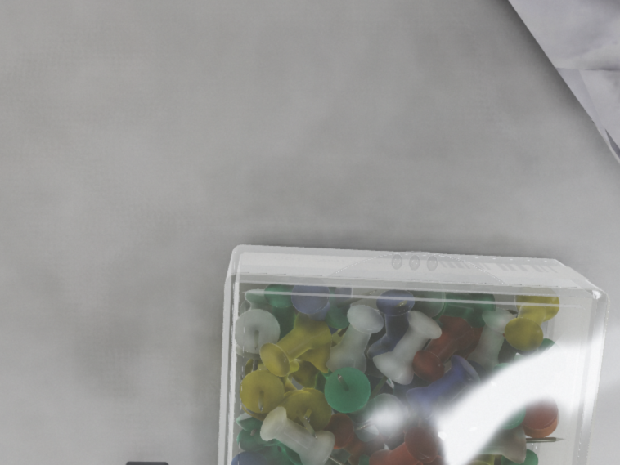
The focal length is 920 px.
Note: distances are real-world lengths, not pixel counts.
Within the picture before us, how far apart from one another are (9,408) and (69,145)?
2.23 inches

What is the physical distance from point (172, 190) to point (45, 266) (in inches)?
1.19

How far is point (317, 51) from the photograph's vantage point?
0.18m

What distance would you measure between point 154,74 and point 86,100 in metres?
0.01

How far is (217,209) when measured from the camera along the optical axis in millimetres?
184

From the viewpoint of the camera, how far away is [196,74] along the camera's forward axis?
0.18 metres

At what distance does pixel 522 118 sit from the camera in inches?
7.24

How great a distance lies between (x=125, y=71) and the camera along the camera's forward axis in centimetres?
17.9

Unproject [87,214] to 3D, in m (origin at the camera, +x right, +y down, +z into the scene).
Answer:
(-0.044, -0.004, 0.183)

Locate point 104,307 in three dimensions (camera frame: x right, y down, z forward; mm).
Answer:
(-42, 15, 187)

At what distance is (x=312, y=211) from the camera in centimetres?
18.5

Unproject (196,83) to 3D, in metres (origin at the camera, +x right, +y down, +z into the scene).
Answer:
(-0.022, -0.029, 0.180)

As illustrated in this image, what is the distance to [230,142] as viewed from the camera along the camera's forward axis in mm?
182

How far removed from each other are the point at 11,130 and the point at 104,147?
0.02m

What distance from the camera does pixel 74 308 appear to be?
18.7cm

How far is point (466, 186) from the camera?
18.6 centimetres

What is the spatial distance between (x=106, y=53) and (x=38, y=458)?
3.37 inches
